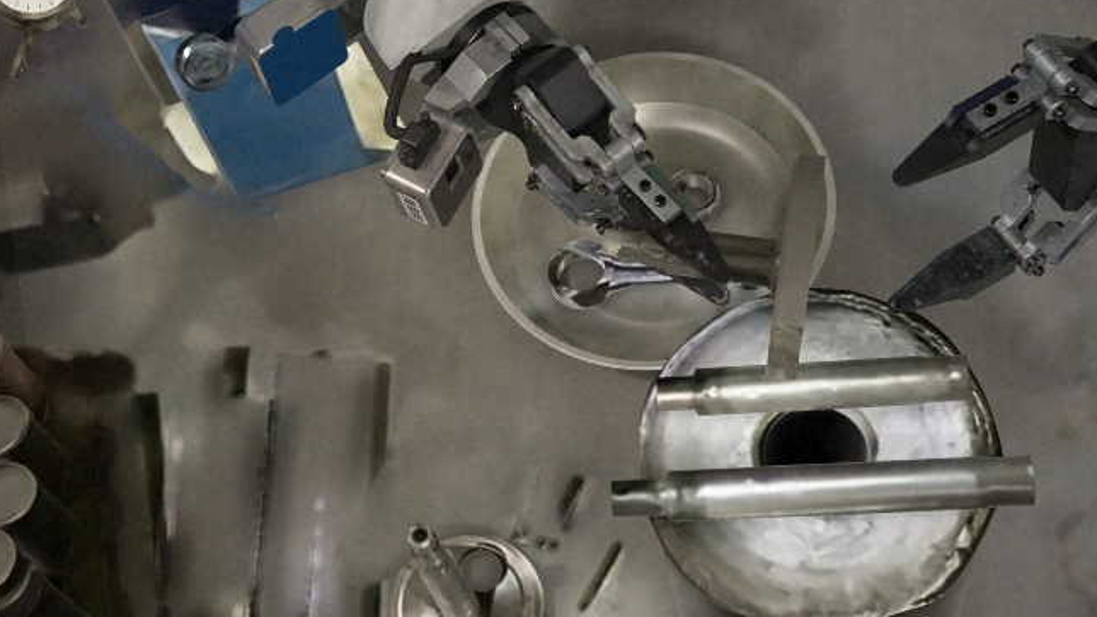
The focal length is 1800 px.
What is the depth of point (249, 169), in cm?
120.4
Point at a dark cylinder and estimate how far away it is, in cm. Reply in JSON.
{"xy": [46, 532], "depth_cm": 107.0}
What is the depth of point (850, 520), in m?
0.837
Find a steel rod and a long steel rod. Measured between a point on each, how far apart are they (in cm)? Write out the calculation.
Steel rod: at (738, 396), depth ≈ 85.3 cm
Long steel rod: at (959, 479), depth ≈ 81.3 cm
Difference in the image plane ≈ 10.0 cm
Depth difference = 85.3 - 81.3 = 4.0 cm
Straight-line distance = √(difference in the image plane² + depth difference²) = √(10.0² + 4.0²) = 10.8 cm
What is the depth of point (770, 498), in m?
0.825
